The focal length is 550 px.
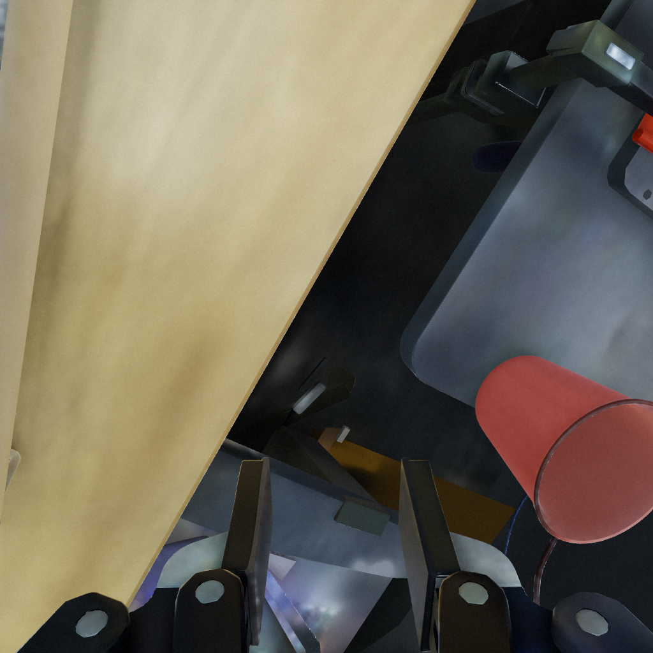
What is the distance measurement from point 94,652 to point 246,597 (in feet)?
0.093

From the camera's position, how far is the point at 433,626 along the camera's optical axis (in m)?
0.107

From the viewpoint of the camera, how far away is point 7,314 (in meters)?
0.171

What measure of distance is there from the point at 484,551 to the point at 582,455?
23.4 cm

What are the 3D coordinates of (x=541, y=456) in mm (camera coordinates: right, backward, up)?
(100, -256, -61)

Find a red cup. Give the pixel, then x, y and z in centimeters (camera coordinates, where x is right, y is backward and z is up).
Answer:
(578, 493), at (13.8, -30.0, -9.2)

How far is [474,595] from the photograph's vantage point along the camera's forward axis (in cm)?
9.8

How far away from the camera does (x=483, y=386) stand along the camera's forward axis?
0.323 meters

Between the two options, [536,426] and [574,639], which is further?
[536,426]

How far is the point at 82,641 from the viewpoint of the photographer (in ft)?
0.292

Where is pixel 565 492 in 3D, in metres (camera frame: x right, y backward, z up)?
(0.131, -0.302, -0.091)

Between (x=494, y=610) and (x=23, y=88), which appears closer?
(x=494, y=610)

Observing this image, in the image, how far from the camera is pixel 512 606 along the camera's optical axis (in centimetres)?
10.2

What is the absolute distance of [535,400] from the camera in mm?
280

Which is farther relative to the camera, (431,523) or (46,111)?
(46,111)

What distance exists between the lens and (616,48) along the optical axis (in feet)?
0.764

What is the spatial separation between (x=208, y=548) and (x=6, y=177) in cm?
10.8

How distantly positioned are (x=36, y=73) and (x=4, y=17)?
0.029 metres
